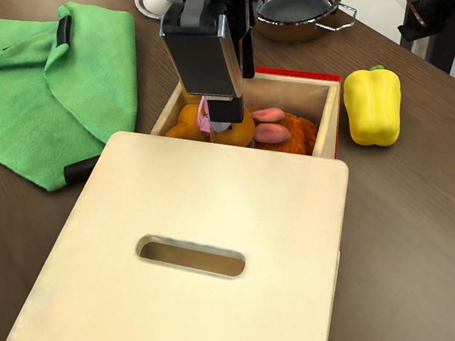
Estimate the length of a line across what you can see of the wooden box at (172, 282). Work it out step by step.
Physical span ≈ 15.0 cm
Edges: (43, 265), (332, 304)
Span in the image = √((332 - 43)² + (304 - 265)²) = 292 px
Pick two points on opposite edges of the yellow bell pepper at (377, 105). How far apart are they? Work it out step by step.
Physical span ≈ 4.5 cm
Edges: (345, 105), (399, 105)
Span in the image = 399 - 345 = 54 px
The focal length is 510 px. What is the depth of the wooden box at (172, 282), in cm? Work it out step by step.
Depth = focal length · physical span / span in the image = 510 · 15.0 / 292 = 26.2 cm
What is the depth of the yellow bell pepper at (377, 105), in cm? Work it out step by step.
Depth = focal length · physical span / span in the image = 510 · 4.5 / 54 = 42.5 cm
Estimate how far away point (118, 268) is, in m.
0.267
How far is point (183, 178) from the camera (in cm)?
29.9
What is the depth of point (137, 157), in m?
0.315
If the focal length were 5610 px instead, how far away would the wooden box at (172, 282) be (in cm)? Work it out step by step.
Depth = focal length · physical span / span in the image = 5610 · 15.0 / 292 = 288.2 cm
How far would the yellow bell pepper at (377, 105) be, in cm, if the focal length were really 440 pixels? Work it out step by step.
Depth = focal length · physical span / span in the image = 440 · 4.5 / 54 = 36.7 cm
